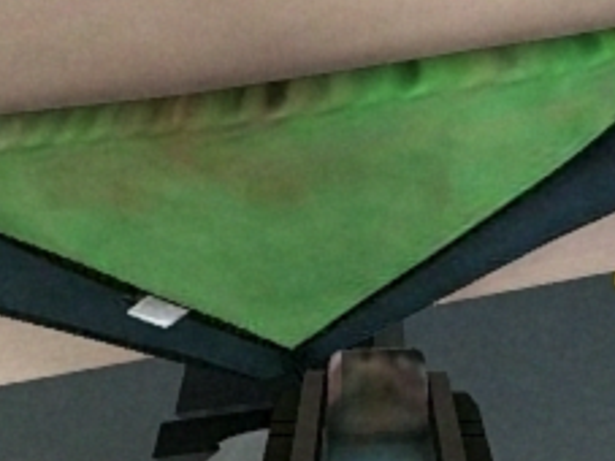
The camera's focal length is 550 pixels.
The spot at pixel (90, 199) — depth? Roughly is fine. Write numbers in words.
Twenty-one centimetres
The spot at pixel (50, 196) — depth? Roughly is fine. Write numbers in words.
Twenty-one centimetres
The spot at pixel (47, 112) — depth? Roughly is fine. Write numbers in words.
Twenty centimetres
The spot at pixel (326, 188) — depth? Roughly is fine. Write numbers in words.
Twenty centimetres
